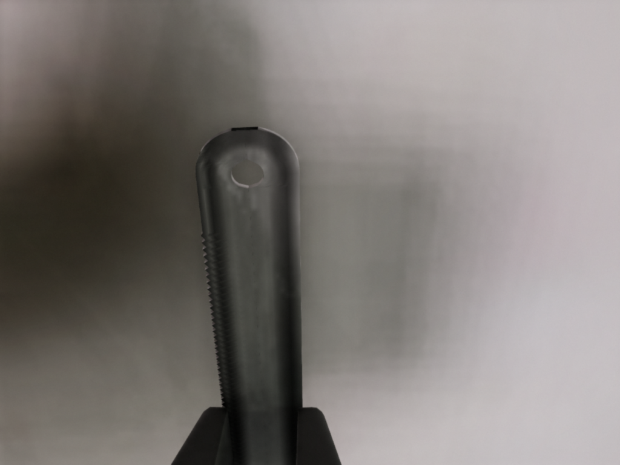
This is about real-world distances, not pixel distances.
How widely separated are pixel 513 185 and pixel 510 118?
0.014 meters

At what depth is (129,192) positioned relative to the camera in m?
0.129

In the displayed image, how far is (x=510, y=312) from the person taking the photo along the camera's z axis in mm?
148

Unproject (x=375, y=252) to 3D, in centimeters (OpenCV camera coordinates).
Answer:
(1.3, 0.4, 13.8)

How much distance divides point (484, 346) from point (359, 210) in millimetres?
48

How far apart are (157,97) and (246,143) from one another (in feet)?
0.168

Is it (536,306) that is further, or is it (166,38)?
(536,306)

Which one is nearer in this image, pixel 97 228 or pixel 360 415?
pixel 97 228

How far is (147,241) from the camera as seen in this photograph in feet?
0.447

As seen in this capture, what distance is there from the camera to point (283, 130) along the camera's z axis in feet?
0.399

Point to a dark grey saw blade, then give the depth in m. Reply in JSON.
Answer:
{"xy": [249, 234], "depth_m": 0.080}

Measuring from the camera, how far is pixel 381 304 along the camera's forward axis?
5.77 inches

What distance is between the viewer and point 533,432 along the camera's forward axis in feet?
0.566

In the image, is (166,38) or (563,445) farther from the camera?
(563,445)

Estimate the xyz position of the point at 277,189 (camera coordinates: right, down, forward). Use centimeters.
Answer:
(-0.4, -0.5, 7.6)

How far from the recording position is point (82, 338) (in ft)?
0.499

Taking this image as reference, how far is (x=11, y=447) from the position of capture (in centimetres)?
17.5

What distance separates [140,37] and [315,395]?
0.303 feet
